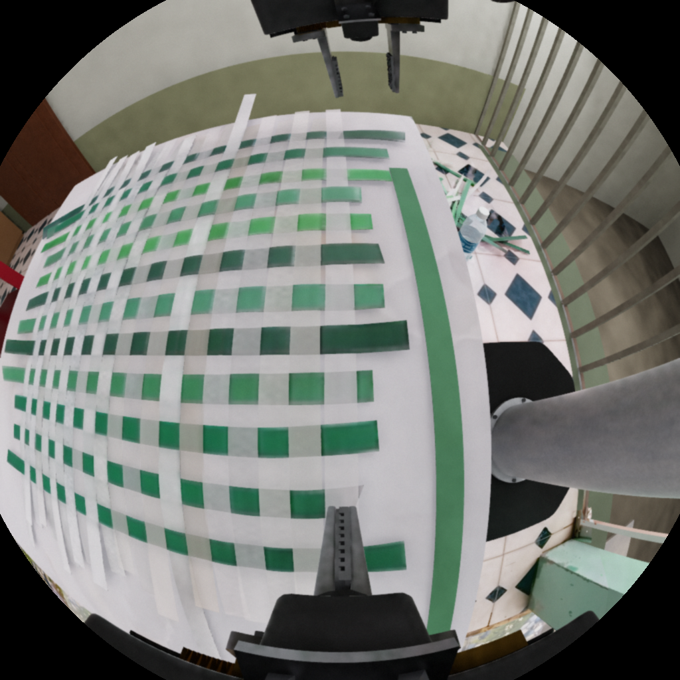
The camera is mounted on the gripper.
whether pixel (483, 134) is farther from the viewer than pixel (143, 344)
True or false?
true
Is the green strip at (448, 390) less than 210 mm from the camera? True or false?
true
how much further is pixel (199, 80) than pixel (509, 544) from the cam
221 mm behind.
Need to know the nearer one: pixel (324, 424) or pixel (190, 252).
Pixel (324, 424) is closest.
